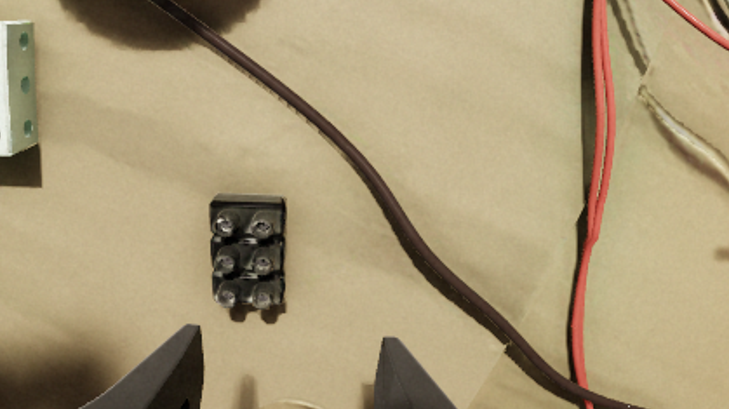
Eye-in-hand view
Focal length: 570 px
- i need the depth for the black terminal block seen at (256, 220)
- 14.7cm, roughly.
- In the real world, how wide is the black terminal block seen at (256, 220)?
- 2.1cm wide.
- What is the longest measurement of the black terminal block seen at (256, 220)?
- It's 3.2cm long.
